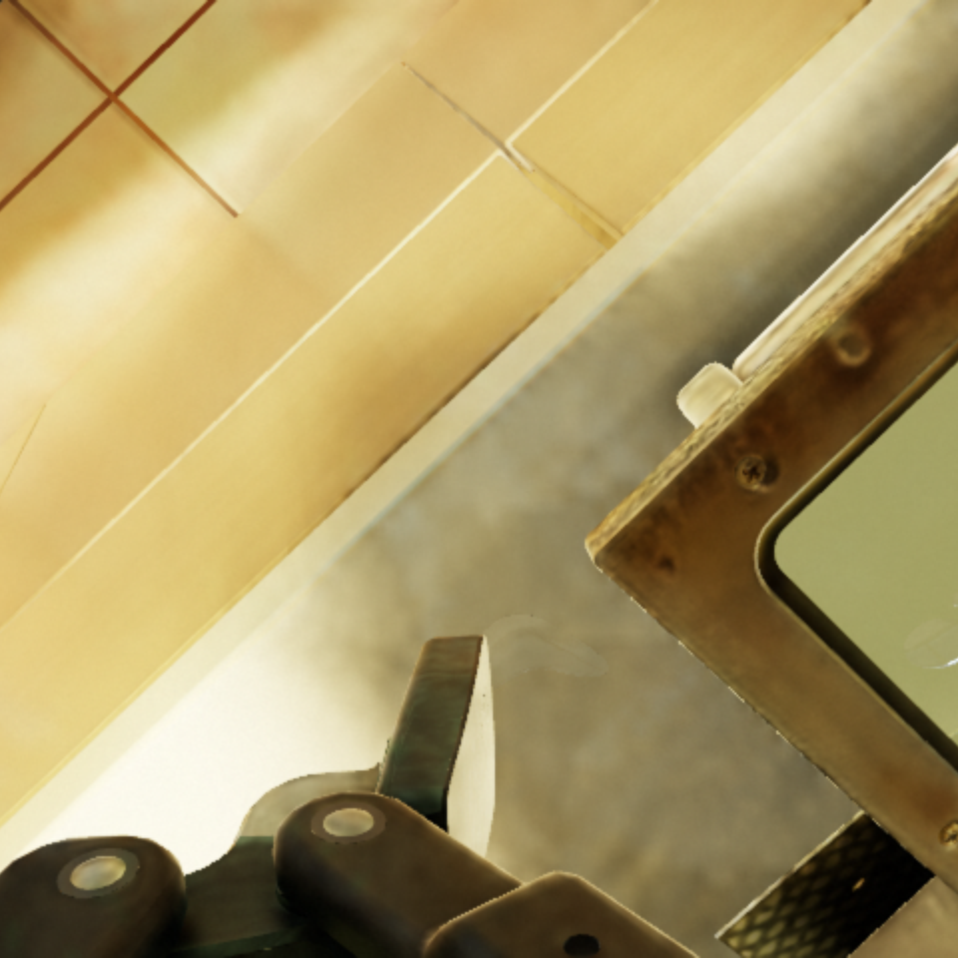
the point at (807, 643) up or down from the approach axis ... down
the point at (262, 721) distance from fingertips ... 10.2in
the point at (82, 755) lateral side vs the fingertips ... left
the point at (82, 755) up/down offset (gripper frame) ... 5.1in down
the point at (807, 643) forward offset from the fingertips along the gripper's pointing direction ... 6.3in
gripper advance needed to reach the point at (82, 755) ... 8.4in
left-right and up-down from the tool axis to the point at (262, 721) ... 5.1in left and 4.3in down
